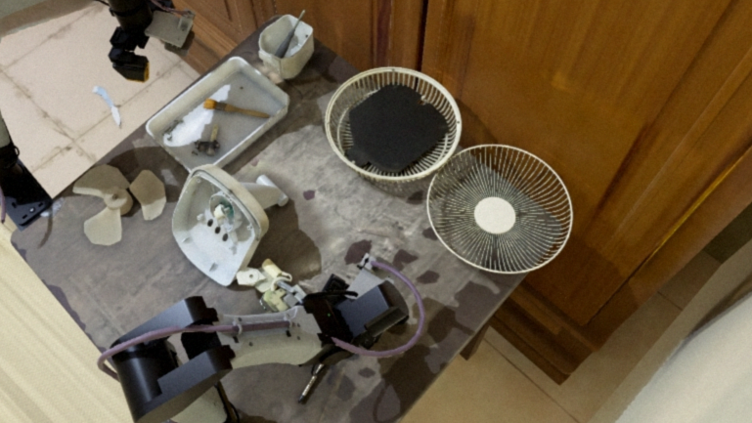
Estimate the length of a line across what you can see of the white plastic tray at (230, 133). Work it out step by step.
Physical span ≈ 24.2 cm
Edge pixels: (171, 155), (267, 78)
Apparent span = √((267 - 171)² + (155 - 78)²) = 123 px
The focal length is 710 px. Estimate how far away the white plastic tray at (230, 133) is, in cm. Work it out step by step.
Distance = focal length · physical span / apparent span = 710 · 24.2 / 123 = 139.7 cm
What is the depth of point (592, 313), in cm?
156.8
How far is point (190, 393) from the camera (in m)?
0.757
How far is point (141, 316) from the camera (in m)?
1.221
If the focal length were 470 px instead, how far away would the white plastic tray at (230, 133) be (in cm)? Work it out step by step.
Distance = focal length · physical span / apparent span = 470 · 24.2 / 123 = 92.5 cm
